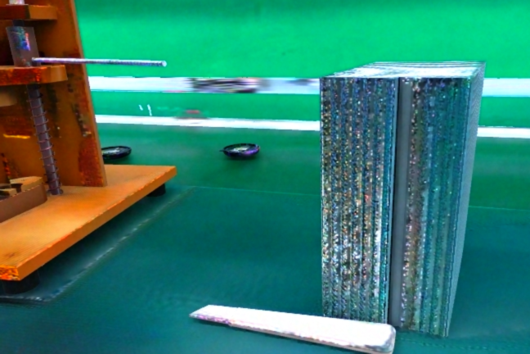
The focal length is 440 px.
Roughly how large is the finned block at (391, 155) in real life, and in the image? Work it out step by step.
Actual span ≈ 12.4 cm
Endpoints: (371, 321), (403, 61)
Span in the image = √((403 - 371)² + (321 - 61)²) = 262 px
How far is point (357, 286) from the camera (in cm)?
21.0
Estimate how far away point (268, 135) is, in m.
0.62
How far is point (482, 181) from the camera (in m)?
0.41
